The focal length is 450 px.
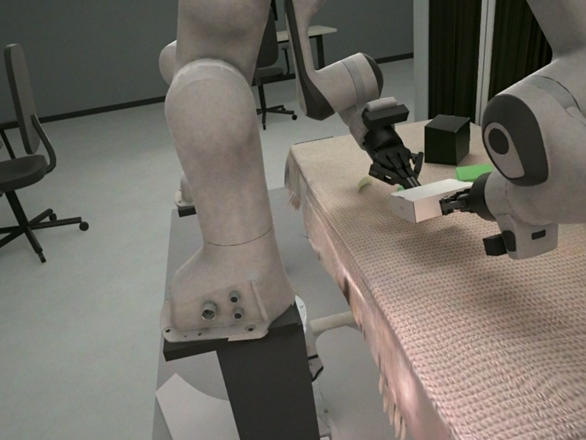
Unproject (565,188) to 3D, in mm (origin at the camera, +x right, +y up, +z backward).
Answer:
(290, 33, -484)

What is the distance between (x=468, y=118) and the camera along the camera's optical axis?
1181 millimetres

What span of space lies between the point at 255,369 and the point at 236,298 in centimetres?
14.8

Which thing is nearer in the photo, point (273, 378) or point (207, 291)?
point (207, 291)

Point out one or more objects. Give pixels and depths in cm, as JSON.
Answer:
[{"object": "black box", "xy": [445, 138], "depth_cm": 114.5}]

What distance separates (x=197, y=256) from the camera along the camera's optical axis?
699 millimetres

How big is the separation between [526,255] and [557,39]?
0.269 metres

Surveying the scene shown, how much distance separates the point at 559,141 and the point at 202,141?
379mm

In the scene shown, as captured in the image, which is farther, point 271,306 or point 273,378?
point 273,378

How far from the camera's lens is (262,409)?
2.523 feet

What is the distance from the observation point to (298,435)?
0.814 meters

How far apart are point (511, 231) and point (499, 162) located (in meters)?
0.115

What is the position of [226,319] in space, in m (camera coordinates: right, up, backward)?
(-0.102, -0.151, -0.685)

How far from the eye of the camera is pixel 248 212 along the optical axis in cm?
62.4

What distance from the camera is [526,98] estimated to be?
487 mm

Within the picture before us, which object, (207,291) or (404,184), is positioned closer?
(207,291)

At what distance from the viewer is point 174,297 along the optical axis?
68.0cm

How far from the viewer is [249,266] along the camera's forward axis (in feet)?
2.156
